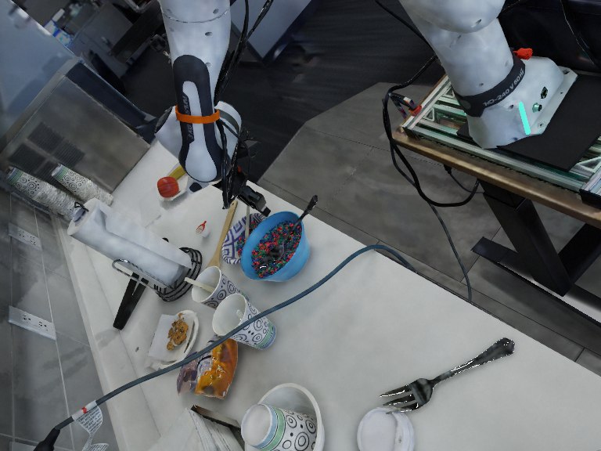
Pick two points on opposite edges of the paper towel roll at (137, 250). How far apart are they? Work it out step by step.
True size ≈ 29.8 cm
Opposite edges: (76, 213), (179, 276)
Apparent size = √((179 − 76)² + (276 − 213)²) = 121 px
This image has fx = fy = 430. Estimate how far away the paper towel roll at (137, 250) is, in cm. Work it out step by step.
Distance from the camera = focal length × true size / apparent size = 430 × 29.8 / 121 = 105.9 cm
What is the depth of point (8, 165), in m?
1.737
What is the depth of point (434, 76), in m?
2.465
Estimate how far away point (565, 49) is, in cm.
85.0
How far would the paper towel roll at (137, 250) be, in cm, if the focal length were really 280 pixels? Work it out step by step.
Distance from the camera = focal length × true size / apparent size = 280 × 29.8 / 121 = 69.0 cm
